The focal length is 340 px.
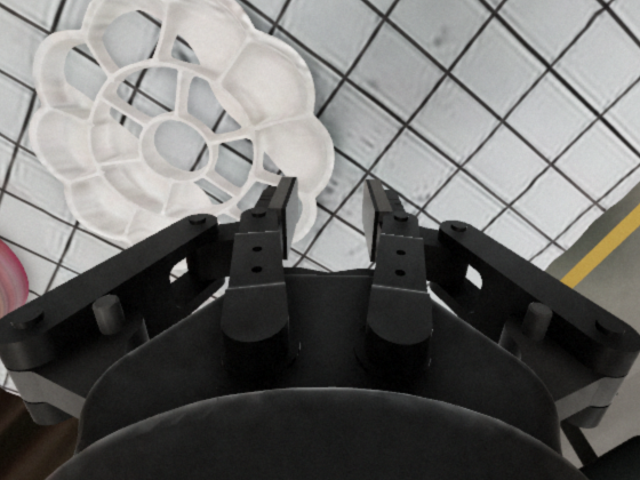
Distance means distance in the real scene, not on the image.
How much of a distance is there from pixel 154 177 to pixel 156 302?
0.535 ft

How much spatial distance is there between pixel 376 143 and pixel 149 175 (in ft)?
0.500

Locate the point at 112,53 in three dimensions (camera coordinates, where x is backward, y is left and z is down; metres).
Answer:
(-0.193, 0.116, -0.107)

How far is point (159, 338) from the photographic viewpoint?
72 millimetres

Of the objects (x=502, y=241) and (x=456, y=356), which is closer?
(x=456, y=356)

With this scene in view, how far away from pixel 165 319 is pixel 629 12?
0.271 metres

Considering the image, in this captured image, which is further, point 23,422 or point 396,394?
point 23,422

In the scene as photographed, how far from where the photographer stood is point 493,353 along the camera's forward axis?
0.222 ft

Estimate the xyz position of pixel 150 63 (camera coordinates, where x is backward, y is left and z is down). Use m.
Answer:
(-0.187, 0.093, -0.099)

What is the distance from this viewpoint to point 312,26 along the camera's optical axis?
0.181m

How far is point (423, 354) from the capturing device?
0.062 m

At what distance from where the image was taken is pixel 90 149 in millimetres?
214

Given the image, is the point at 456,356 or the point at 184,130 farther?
the point at 184,130

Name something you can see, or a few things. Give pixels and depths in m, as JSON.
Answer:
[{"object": "white flower-shaped paint palette", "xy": [71, 137], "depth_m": 0.222}]

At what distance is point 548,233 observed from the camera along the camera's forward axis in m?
0.241

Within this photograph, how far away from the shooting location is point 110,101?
0.653 feet

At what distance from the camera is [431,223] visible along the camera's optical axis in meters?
0.242
